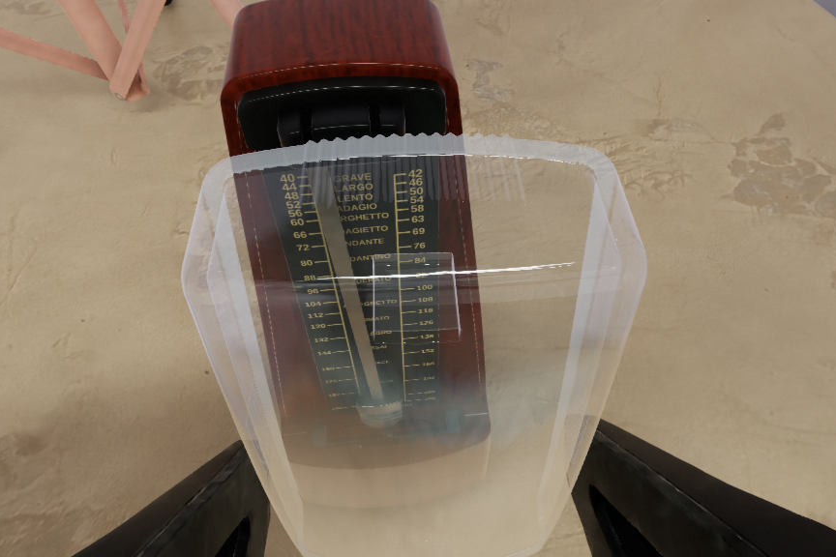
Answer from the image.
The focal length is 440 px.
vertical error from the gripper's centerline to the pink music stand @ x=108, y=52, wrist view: 0.096 m up
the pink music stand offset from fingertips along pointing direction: 0.260 m
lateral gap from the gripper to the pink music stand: 0.188 m to the left
